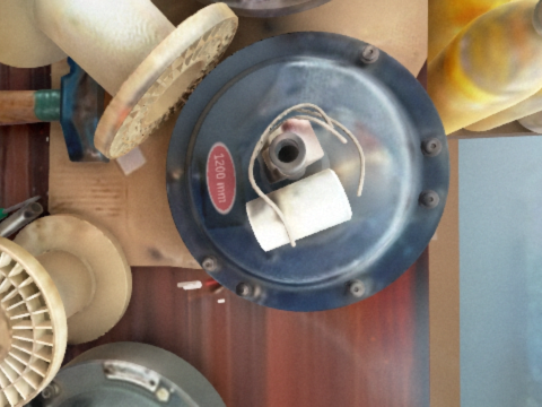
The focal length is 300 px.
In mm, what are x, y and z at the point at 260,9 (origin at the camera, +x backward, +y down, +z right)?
(-179, -115, -7)

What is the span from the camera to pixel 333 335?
0.26 meters

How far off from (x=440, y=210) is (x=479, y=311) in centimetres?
109.6

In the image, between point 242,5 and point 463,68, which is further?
point 463,68

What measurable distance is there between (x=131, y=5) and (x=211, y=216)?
129mm

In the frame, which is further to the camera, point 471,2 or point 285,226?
point 471,2

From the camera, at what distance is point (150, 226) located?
262 mm

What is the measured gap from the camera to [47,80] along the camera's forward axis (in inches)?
10.99

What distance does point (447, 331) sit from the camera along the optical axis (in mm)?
974

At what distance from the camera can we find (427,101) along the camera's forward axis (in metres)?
0.19

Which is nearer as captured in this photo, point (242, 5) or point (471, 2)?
point (242, 5)

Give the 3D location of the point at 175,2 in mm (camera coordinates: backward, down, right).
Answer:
(-257, -174, -84)

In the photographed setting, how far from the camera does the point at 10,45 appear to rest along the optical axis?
167 mm

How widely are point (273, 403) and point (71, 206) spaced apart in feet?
0.83

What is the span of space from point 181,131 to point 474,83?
0.749 feet

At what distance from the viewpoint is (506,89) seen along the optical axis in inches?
9.44

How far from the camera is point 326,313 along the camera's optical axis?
10.09 inches

